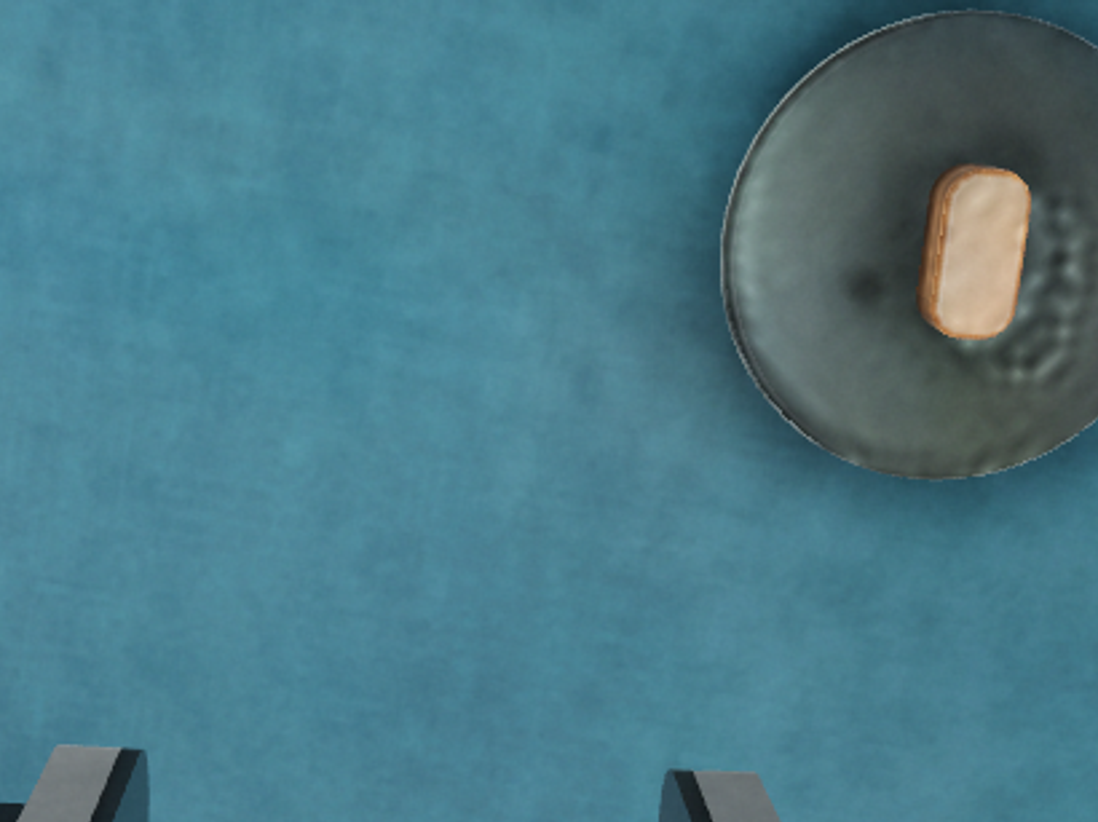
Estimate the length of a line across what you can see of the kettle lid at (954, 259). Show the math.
Physical size ≈ 6.2 cm
Edge pixels: (954, 10), (954, 479)
Apparent size = 479 - 10 = 469 px
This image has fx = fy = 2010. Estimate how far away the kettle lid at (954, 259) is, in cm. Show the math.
Depth = focal length * physical size / apparent size = 2010 * 6.2 / 469 = 26.6 cm
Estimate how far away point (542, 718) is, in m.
0.31
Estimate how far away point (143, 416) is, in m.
0.29
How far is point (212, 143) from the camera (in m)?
0.28
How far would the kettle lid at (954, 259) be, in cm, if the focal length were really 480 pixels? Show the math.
Depth = focal length * physical size / apparent size = 480 * 6.2 / 469 = 6.3 cm
